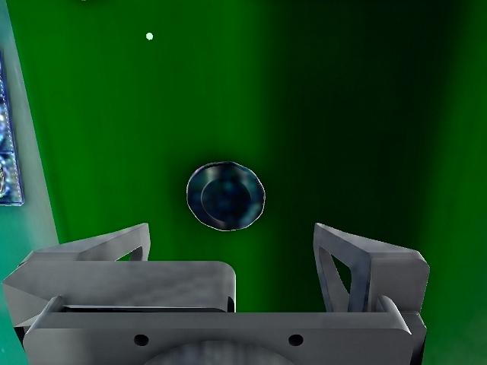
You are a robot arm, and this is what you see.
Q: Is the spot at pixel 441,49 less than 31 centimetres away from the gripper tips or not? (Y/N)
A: Y
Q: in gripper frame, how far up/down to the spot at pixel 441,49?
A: up by 9.1 centimetres
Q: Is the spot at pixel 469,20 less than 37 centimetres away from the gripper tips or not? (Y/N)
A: Y
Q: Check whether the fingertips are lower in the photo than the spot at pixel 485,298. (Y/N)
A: N
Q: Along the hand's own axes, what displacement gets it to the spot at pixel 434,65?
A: right by 12.4 centimetres, up by 8.2 centimetres, forward by 6.4 centimetres
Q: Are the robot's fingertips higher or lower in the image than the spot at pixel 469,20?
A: lower
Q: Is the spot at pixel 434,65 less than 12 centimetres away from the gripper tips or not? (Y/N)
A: N
